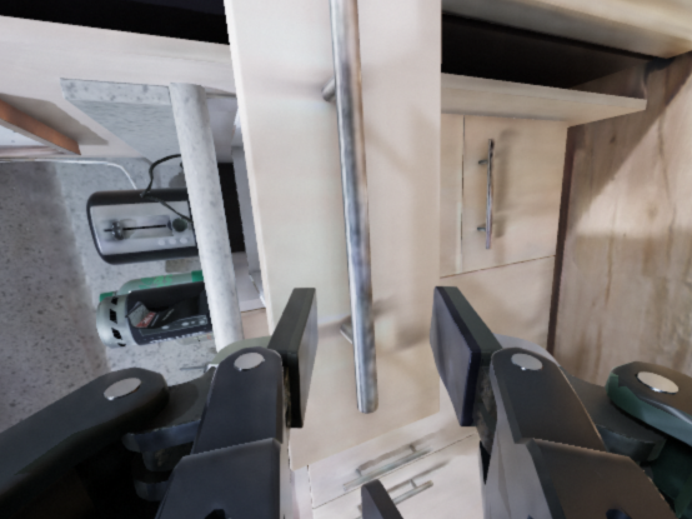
Operator: Estimate depth: the drawer near (514, 175). (Unit: cm)
Robot: 63.6 centimetres.
Operator: camera to the point at (155, 81) distance pls
(Unit: cm)
Robot: 37.4 centimetres.
Operator: Now determine: the point at (390, 299) or the point at (538, 343), which is farther from the camera?
Robot: The point at (538, 343).
